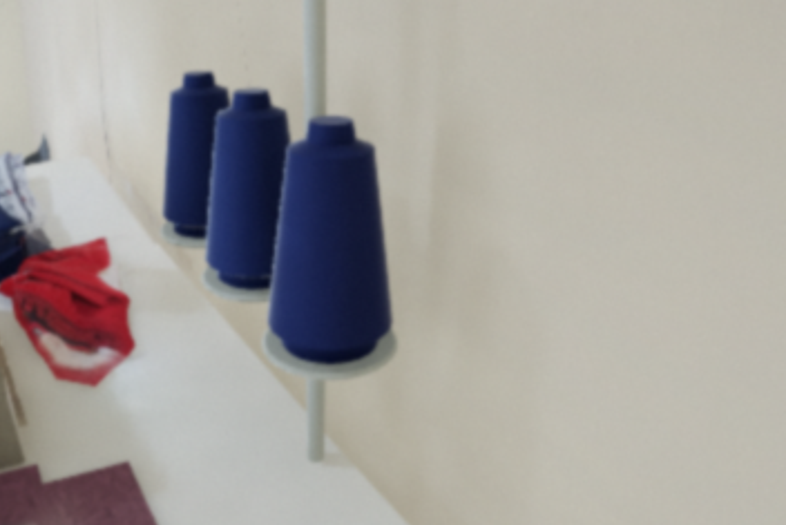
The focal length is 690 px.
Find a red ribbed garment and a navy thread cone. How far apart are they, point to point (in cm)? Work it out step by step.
Red ribbed garment: at (65, 287), depth: about 74.8 cm
Navy thread cone: at (327, 244), depth: about 36.3 cm
Gap in the image plane: about 28.2 cm
Depth gap = 74.8 - 36.3 = 38.5 cm
Distance = sqrt(gap in the image plane^2 + depth gap^2) = sqrt(28.2^2 + 38.5^2) = 47.7 cm
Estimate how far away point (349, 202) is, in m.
0.357
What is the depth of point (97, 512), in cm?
46.5
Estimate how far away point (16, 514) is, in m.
0.458
